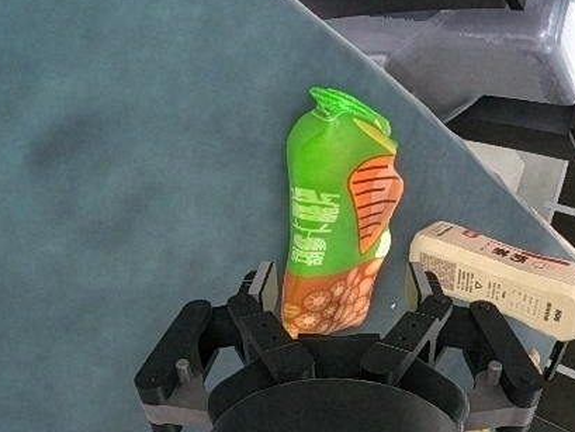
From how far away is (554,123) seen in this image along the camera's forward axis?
0.671 metres

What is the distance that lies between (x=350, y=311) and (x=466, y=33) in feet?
1.510

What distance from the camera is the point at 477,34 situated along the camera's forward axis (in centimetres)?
53.7

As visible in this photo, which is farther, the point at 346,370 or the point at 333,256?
the point at 333,256

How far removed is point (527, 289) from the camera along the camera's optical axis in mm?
309

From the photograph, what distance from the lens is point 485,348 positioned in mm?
140

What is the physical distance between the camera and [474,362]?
15.5 centimetres

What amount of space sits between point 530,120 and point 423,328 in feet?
2.423

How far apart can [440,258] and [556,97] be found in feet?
1.379

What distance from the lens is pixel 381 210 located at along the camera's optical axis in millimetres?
291

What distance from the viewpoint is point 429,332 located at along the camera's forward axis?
142mm

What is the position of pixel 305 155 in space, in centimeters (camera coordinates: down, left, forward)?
(-3.9, -1.1, 27.0)

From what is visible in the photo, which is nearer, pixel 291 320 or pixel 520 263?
pixel 291 320

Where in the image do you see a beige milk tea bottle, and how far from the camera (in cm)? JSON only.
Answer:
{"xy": [471, 262], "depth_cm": 35.1}

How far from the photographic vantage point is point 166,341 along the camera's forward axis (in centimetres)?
15.2

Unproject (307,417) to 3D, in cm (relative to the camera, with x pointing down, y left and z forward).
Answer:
(4.2, -0.3, 8.2)

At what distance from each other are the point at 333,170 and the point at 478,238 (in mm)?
192
